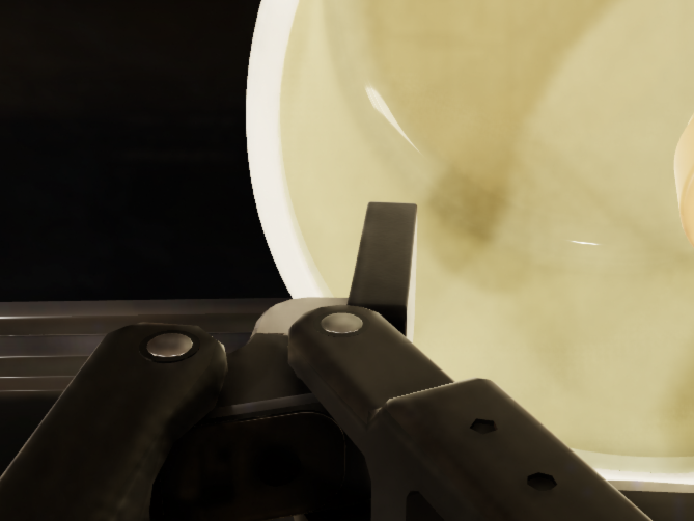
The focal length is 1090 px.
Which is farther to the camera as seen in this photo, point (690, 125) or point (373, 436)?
point (690, 125)

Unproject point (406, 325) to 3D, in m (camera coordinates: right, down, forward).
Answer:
(0.007, 0.008, 0.131)

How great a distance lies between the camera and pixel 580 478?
3.52 inches

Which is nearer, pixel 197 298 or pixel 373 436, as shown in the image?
pixel 373 436

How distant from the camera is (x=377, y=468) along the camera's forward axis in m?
0.10

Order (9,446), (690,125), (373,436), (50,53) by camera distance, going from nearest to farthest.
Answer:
(373,436) → (690,125) → (50,53) → (9,446)

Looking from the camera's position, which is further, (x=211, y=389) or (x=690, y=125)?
(x=690, y=125)

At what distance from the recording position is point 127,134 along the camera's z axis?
0.41m

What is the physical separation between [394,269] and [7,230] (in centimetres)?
32.2

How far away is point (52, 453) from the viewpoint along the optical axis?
0.330 feet

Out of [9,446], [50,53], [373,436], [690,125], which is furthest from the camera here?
[9,446]

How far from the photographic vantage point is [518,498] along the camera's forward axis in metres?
0.09

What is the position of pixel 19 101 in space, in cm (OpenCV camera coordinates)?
(-11.7, -5.7, 39.9)

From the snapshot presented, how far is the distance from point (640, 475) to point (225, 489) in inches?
9.37

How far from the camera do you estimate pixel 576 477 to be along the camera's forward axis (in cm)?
9.0

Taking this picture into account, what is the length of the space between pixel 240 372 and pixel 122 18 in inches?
11.02

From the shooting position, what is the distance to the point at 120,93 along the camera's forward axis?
0.40 metres

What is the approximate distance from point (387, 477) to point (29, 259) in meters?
0.36

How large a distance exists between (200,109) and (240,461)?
0.29 m

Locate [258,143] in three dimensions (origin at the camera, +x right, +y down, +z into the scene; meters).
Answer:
(-0.021, -0.028, 0.262)

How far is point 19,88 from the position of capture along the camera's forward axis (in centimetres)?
39.6

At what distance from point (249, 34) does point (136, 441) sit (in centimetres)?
29.5

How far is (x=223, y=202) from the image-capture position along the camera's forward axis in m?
0.42
